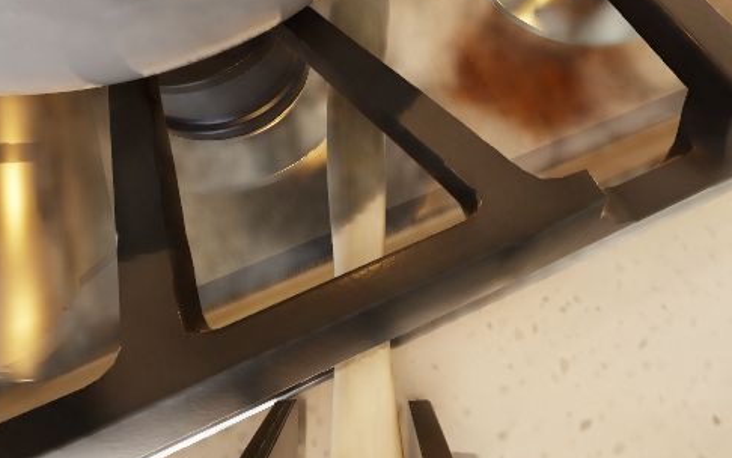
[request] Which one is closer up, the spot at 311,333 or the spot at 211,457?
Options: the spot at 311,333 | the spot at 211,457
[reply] the spot at 311,333
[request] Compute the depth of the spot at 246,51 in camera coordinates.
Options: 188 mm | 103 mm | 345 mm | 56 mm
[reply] 103 mm
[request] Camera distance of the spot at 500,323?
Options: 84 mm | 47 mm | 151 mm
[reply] 84 mm
